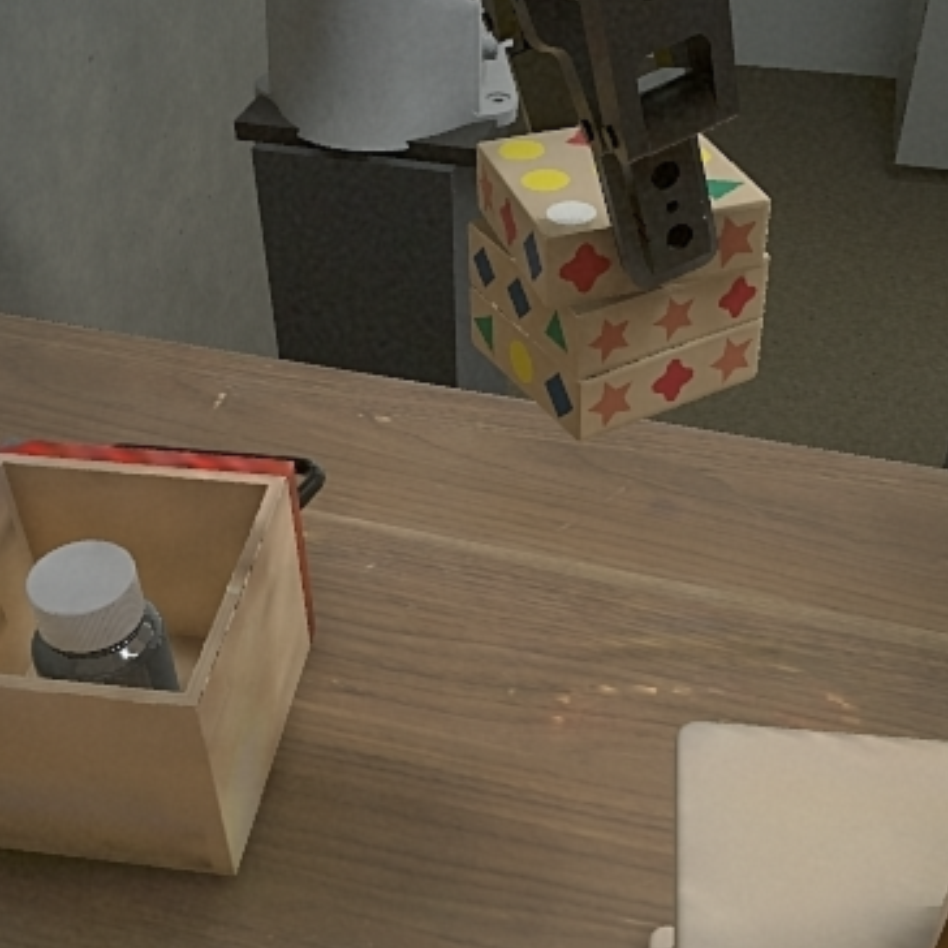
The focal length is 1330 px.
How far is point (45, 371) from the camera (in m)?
0.69
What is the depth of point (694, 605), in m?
0.55
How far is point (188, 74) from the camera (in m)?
1.66
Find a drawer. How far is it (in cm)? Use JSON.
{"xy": [194, 774], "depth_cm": 42.3}
